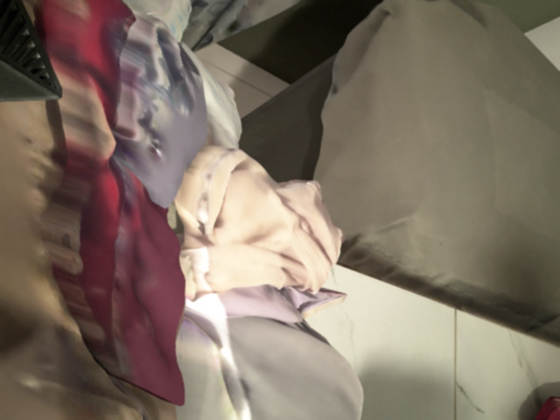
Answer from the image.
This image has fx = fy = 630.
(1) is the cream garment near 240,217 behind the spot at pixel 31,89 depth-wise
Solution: yes
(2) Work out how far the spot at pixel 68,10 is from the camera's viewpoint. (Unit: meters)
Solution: I'd estimate 0.295m.
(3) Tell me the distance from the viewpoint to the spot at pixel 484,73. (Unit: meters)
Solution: I'd say 1.278m.
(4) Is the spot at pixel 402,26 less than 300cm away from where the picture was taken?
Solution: yes
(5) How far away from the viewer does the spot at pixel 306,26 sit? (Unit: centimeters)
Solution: I'd say 205.3cm.
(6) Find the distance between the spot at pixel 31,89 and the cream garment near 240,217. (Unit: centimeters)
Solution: The distance is about 18.3cm.
